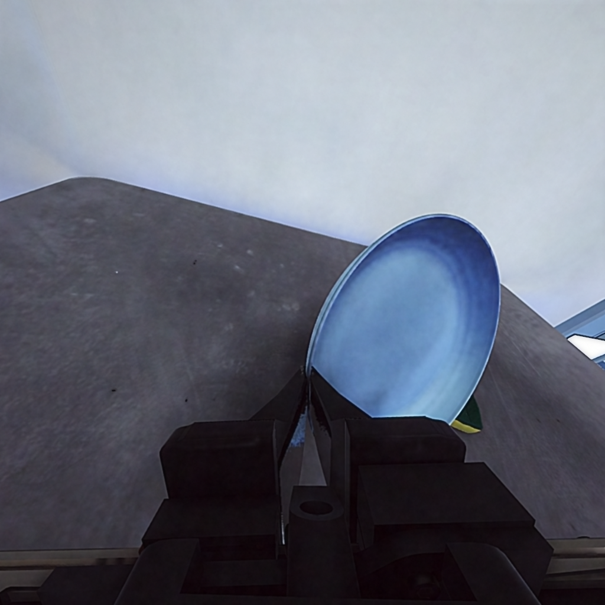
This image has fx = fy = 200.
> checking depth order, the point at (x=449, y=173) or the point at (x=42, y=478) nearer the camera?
the point at (x=42, y=478)
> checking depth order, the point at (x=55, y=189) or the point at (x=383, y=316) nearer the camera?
the point at (x=383, y=316)
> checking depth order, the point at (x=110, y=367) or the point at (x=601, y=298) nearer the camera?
the point at (x=110, y=367)
